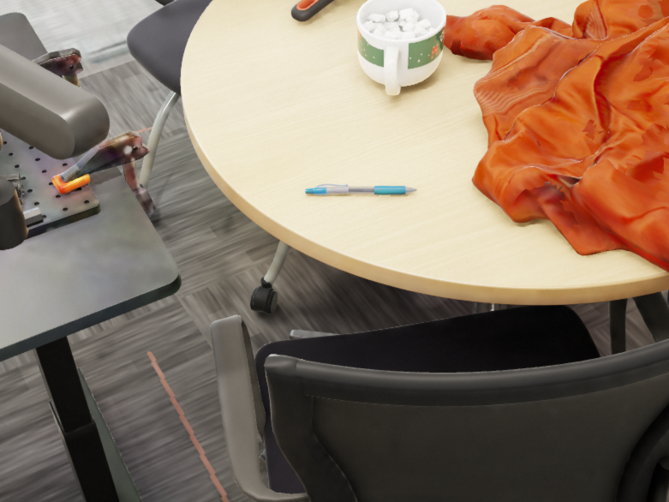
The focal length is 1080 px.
Need depth of the chair at 397,426 from the camera. -> 0.99 m
Need depth of the blue pen at 327,191 from the camera. -> 1.34 m
Need depth of the surface at 137,146 from the camera. -> 1.25 m
Need depth of the surface at 312,270 from the camera. -> 2.23 m
Need depth of the surface at 350,493 from the camera. -> 1.12 m
Need depth of the orange-red cloth at 648,72 from the camera. -> 1.30 m
I need to know which of the surface at 41,476 and the surface at 222,238 is farther from the camera. -> The surface at 222,238
dist the chair at 397,426 to the orange-red cloth at 648,72? -> 0.57 m
